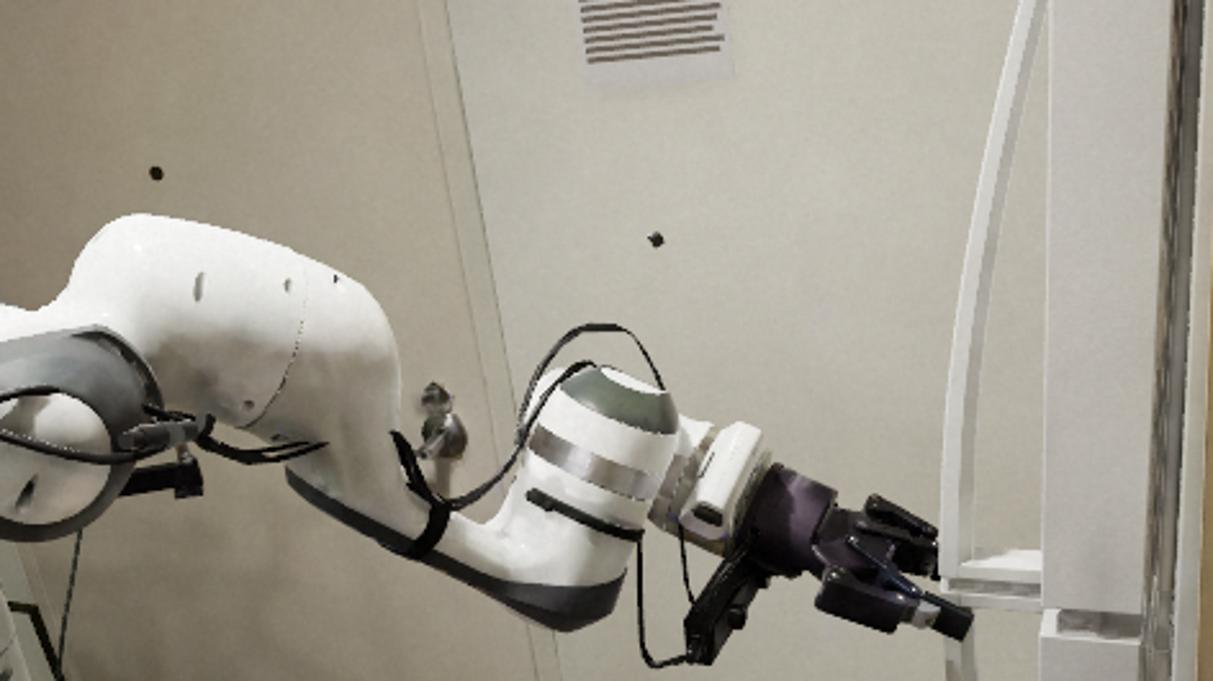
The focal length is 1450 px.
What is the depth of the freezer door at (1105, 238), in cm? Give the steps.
Actual size ≈ 13.1 cm
Edge pixels: (968, 232), (1192, 243)
Apparent size = √((1192 - 968)² + (243 - 232)²) = 224 px
Distance from the camera = focal length · actual size / apparent size = 1450 · 13.1 / 224 = 84.8 cm
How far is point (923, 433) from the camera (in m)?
1.83
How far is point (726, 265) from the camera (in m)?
1.82
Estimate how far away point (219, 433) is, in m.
2.24
